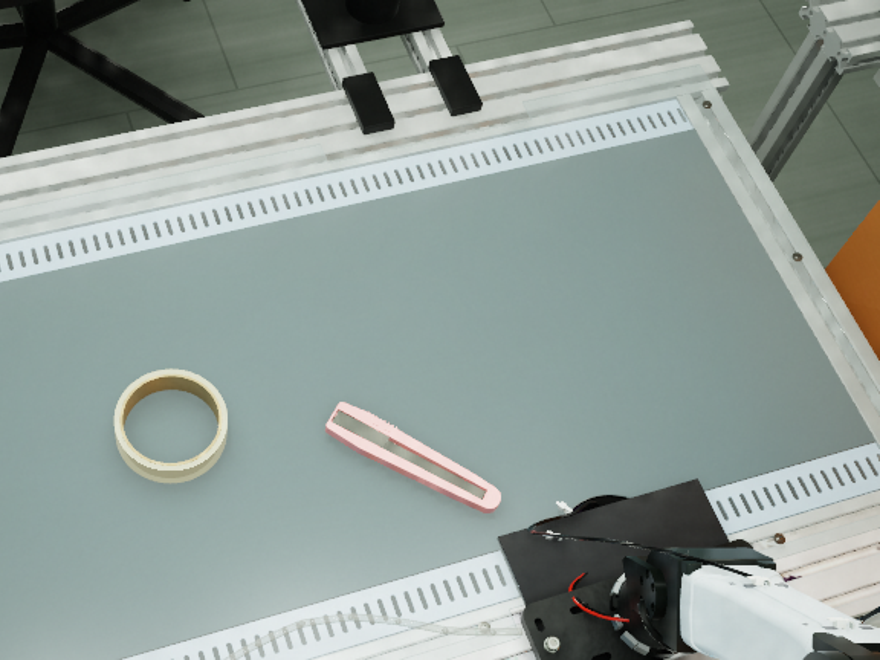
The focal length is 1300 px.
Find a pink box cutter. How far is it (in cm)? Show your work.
Pixel: (362, 425)
Opposite edges: (331, 415), (497, 504)
Apparent size = sqrt((497 - 331)^2 + (504 - 415)^2) = 188 px
Actual size: about 15.1 cm
Depth = focal length * actual size / apparent size = 1300 * 15.1 / 188 = 104.4 cm
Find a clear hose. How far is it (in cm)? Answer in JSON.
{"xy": [275, 633], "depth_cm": 96.7}
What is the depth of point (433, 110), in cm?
126.7
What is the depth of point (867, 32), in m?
1.345
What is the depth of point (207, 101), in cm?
220.9
